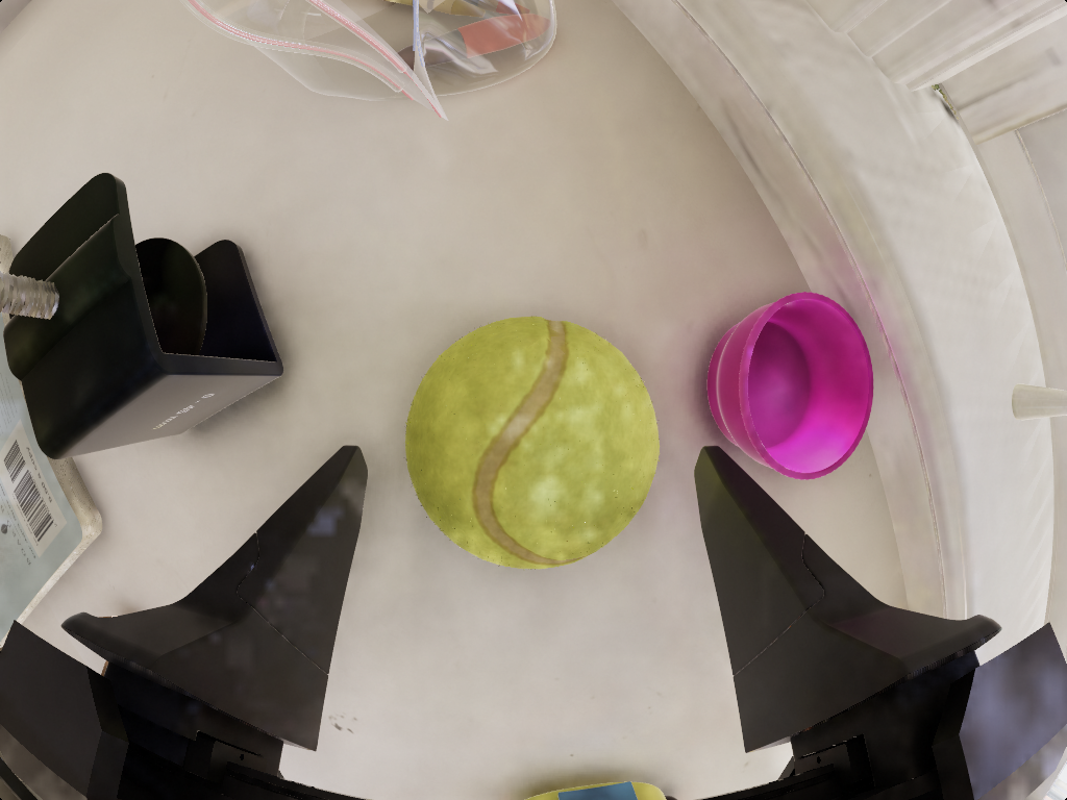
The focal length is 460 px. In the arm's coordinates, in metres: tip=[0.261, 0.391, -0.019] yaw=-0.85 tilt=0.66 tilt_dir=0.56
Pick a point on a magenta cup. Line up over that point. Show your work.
Magenta cup: pixel (811, 360)
Where the gripper would land: (517, 442)
Offset right in the picture: about 0.109 m
Offset up in the picture: about 0.028 m
Picture right, in the arm's axes = (cos(yaw), sin(yaw)) = (cos(-0.85), sin(-0.85)) = (0.660, -0.751)
Picture up, in the arm's axes = (-sin(yaw), cos(yaw)) = (0.751, 0.660)
Move = offset right * picture right + offset up * picture up = 0.109 * (0.660, -0.751) + 0.028 * (0.751, 0.660) = (0.093, -0.063) m
Target = tip + move = (0.261, 0.391) + (0.093, -0.063) = (0.354, 0.328) m
Length of the move = sqrt(0.093^2 + (-0.063)^2) = 0.112 m
Lined up before moving (within 0.02 m)? 0.112 >= 0.02, so no
